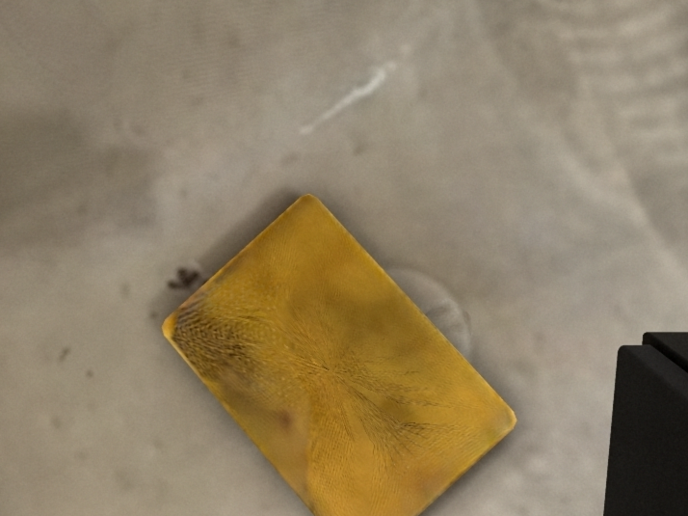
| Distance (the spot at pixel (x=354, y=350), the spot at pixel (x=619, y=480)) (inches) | 7 |
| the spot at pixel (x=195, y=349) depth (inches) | 10 |
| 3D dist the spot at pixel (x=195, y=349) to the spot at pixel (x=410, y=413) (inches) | 3 |
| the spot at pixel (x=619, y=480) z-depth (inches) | 3 |
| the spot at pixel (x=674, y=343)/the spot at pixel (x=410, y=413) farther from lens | spot at pixel (x=410, y=413) |
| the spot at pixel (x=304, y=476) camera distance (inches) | 9 |
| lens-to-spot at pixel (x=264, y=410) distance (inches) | 10 |
